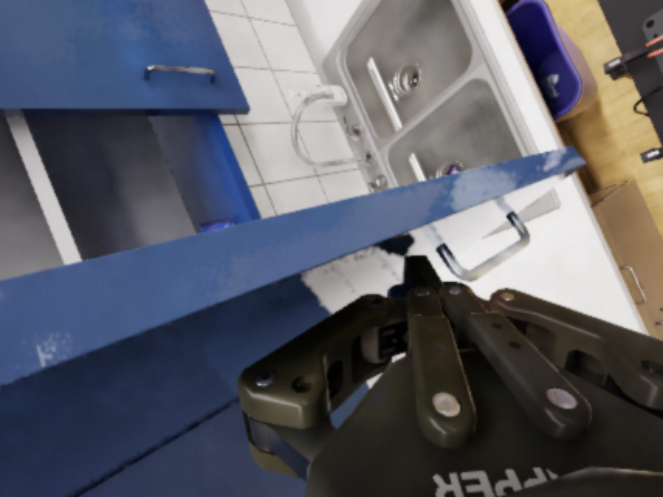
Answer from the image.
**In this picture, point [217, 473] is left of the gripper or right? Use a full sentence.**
Relative to the end effector, point [217, 473] falls on the left.

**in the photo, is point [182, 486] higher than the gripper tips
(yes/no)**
No.

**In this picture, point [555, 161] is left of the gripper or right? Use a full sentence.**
Relative to the end effector, point [555, 161] falls on the right.

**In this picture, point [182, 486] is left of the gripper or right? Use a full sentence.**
Relative to the end effector, point [182, 486] falls on the left.

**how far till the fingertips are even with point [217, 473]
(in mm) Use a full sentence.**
The axial distance from the jaws to point [217, 473] is 147 millimeters.

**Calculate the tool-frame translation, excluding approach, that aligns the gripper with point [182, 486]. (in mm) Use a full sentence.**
To line the gripper up with point [182, 486] in its own frame, it should move 244 millimeters left and 342 millimeters down.

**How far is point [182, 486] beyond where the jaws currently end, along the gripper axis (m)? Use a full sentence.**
Moving straight along its axis, the tool tip reaches the level of point [182, 486] after 0.125 meters.

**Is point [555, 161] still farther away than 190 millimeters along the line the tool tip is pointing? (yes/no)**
No

